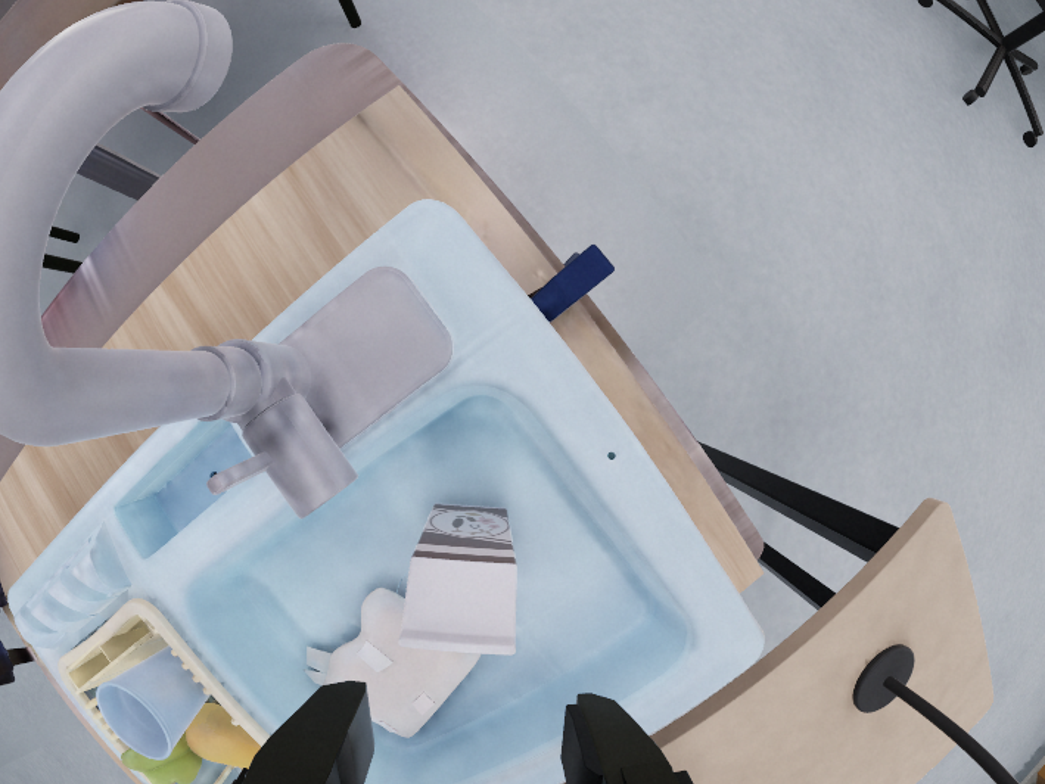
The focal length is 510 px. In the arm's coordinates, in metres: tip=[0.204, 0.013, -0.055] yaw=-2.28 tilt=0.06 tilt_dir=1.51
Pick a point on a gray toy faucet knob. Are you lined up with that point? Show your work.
Gray toy faucet knob: pixel (304, 473)
Where the gripper would land: (475, 645)
Offset right in the picture ≈ -0.052 m
Offset up in the picture ≈ 0.064 m
Picture right, in the arm's axes = (cos(yaw), sin(yaw)) = (cos(-2.28), sin(-2.28)) = (-0.651, -0.759)
Picture up, in the arm's axes = (-sin(yaw), cos(yaw)) = (0.759, -0.651)
Move = offset right × picture right + offset up × picture up = -0.052 × (-0.651, -0.759) + 0.064 × (0.759, -0.651) = (0.082, -0.002) m
Goal = tip + move = (0.204, 0.013) + (0.082, -0.002) = (0.286, 0.011) m
Distance to move = √(0.082² + (-0.002)²) = 0.082 m
Lined up (within 0.02 m)? 0.082 ≥ 0.02, so no
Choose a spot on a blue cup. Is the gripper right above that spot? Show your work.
Blue cup: pixel (161, 711)
Where the gripper would land: (475, 645)
Offset right in the picture ≈ -0.151 m
Offset up in the picture ≈ -0.069 m
Picture right, in the arm's axes = (cos(yaw), sin(yaw)) = (cos(-2.28), sin(-2.28)) = (-0.651, -0.759)
Picture up, in the arm's axes = (-sin(yaw), cos(yaw)) = (0.759, -0.651)
Move = offset right × picture right + offset up × picture up = -0.151 × (-0.651, -0.759) + (-0.069) × (0.759, -0.651) = (0.046, 0.160) m
Goal = tip + move = (0.204, 0.013) + (0.046, 0.160) = (0.250, 0.173) m
Distance to move = √(0.046² + 0.160²) = 0.166 m
Lined up (within 0.02 m)? 0.166 ≥ 0.02, so no
